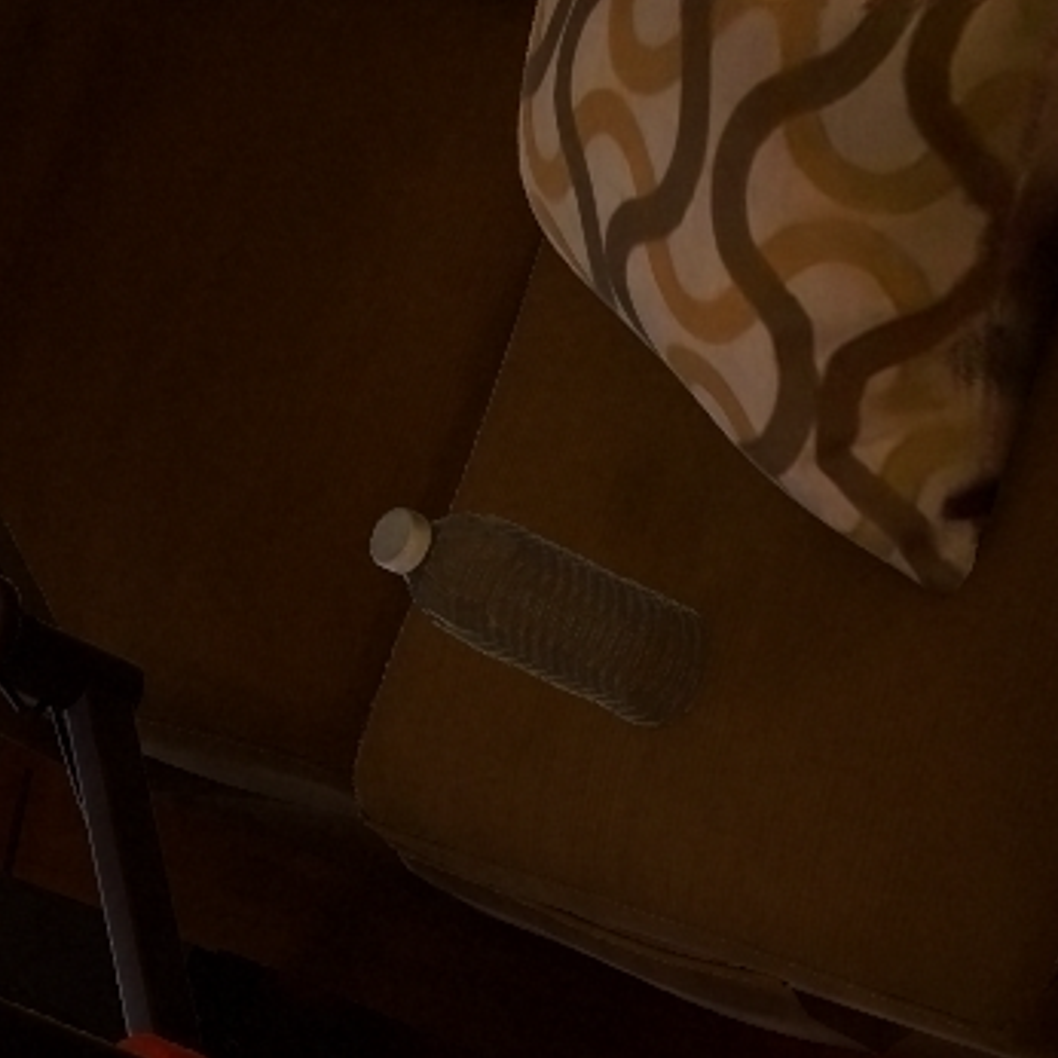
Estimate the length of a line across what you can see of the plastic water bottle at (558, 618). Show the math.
Actual size ≈ 6.1 cm
Edges: (532, 675), (587, 559)
Apparent size = √((587 − 532)² + (675 − 559)²) = 128 px
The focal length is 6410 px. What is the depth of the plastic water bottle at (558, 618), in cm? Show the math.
Depth = focal length × actual size ÷ apparent size = 6410 × 6.1 ÷ 128 = 305.5 cm
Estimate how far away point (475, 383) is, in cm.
335.0
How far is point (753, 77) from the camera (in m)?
2.951
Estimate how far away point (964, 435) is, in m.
2.954
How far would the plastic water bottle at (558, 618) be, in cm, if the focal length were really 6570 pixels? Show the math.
Depth = focal length × actual size ÷ apparent size = 6570 × 6.1 ÷ 128 = 313.1 cm
